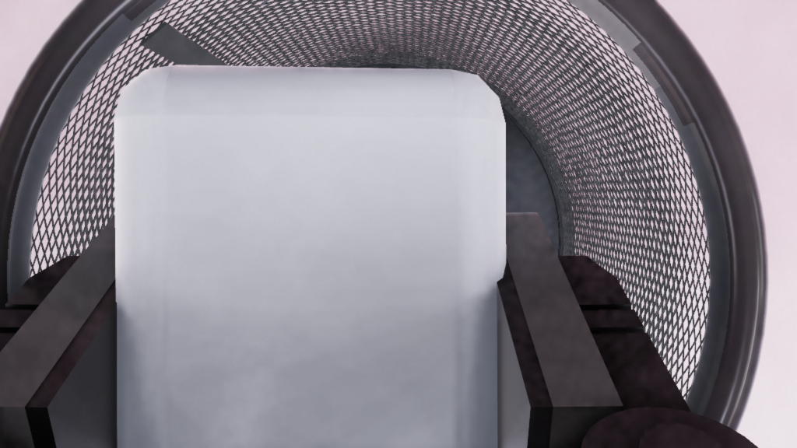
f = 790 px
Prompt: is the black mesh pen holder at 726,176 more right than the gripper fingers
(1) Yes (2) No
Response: (1)

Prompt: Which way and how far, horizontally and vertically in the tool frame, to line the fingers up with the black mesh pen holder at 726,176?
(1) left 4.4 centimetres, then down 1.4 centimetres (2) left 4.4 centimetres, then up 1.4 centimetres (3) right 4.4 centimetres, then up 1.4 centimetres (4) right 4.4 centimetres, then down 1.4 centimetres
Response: (3)

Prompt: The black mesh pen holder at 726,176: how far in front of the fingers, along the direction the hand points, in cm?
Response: 0.5 centimetres.

